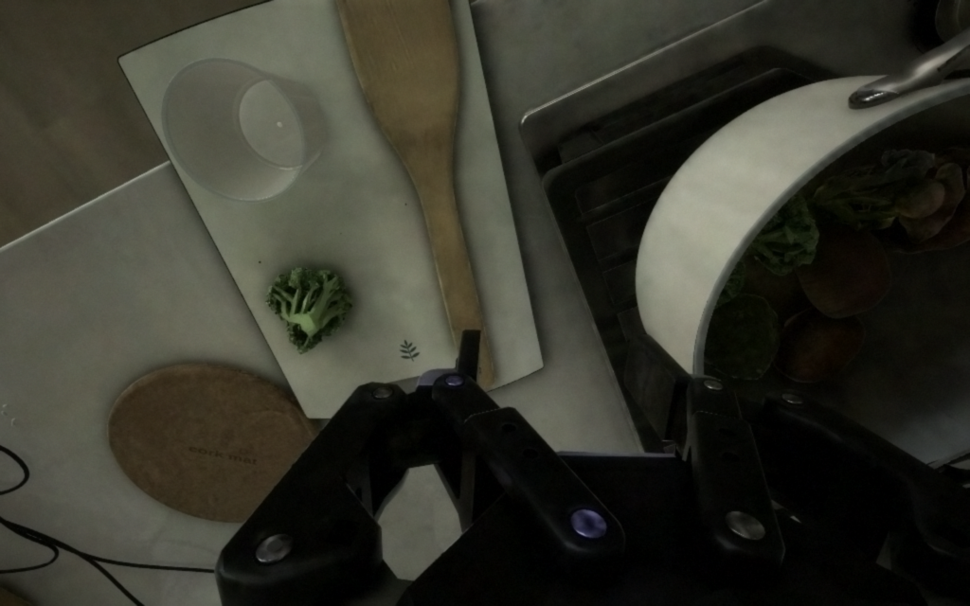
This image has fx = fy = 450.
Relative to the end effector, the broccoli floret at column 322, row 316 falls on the left.
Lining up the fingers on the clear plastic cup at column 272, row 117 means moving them 6.1 inches to the left and 3.6 inches up.
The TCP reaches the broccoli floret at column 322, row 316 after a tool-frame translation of 5.4 inches to the left, 1.6 inches down and 5.7 inches forward.
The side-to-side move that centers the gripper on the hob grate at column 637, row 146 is 2.7 inches to the right.
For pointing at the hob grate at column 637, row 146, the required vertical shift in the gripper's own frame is up.
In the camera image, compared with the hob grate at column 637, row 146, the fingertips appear lower.
